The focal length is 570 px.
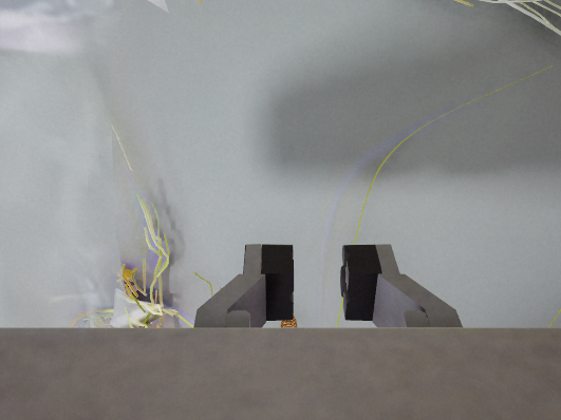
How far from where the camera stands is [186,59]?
19.6cm

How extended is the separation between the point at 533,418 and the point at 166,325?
0.183m

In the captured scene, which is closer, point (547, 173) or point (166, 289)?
point (547, 173)

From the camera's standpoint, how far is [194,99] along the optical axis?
0.668 feet

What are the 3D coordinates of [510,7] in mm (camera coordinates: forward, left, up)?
(188, -75, 66)

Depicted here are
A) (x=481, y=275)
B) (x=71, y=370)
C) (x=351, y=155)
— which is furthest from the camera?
(x=481, y=275)

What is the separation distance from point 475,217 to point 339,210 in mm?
55

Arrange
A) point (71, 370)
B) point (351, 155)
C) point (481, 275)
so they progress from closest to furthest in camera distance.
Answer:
point (71, 370) → point (351, 155) → point (481, 275)

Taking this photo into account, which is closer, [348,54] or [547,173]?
[348,54]

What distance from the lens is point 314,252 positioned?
23.9 cm

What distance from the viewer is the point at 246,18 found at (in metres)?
0.189

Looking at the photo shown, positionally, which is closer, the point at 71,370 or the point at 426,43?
the point at 71,370

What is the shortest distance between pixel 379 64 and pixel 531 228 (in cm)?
9.7

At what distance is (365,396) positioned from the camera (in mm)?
112

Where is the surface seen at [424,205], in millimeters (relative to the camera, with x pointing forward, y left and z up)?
(228, -57, 2)

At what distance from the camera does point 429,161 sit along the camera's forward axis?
217mm

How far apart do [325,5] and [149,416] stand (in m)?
0.138

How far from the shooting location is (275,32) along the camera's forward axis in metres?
0.192

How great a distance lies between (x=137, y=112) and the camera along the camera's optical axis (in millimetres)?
206

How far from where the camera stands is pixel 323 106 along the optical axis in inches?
8.08

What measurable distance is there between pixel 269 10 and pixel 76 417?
0.449 ft

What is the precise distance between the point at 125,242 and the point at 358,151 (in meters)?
0.102

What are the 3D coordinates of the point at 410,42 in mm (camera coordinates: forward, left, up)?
(194, -44, 56)
